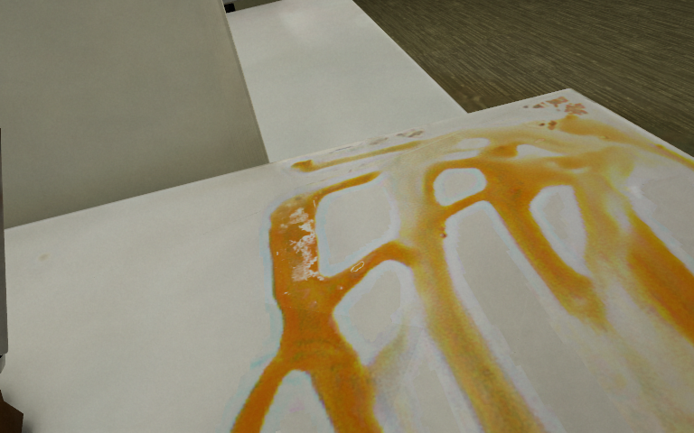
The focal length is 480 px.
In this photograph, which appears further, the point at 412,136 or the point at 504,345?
the point at 412,136

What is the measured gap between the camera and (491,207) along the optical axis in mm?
271

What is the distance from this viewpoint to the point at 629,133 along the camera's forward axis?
1.008ft

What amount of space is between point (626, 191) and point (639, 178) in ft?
0.05

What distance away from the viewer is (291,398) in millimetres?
192

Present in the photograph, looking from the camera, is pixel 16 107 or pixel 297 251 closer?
pixel 297 251

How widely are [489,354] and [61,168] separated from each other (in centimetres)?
32.1

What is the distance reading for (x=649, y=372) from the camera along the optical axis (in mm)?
173

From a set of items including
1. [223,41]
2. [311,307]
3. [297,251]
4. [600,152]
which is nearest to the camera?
[311,307]

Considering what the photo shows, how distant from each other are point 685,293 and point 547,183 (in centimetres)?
9.9

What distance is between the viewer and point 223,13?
310mm

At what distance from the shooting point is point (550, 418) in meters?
0.17

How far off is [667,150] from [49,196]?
423 mm

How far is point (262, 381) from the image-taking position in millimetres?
201

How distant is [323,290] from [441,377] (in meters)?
0.08

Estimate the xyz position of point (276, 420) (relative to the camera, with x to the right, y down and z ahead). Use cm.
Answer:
(-2.8, 8.0, 18.5)

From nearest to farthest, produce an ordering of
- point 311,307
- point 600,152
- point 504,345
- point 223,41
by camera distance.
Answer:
point 504,345
point 311,307
point 600,152
point 223,41

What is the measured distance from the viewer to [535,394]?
0.17 m

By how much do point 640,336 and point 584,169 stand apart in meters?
0.13

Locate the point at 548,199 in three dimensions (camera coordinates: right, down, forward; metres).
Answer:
(0.113, -0.009, 0.266)

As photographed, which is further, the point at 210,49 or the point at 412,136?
the point at 412,136

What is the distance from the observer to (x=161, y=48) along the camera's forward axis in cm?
31.4

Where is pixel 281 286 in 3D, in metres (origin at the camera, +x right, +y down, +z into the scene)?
(-0.034, 0.037, 0.248)
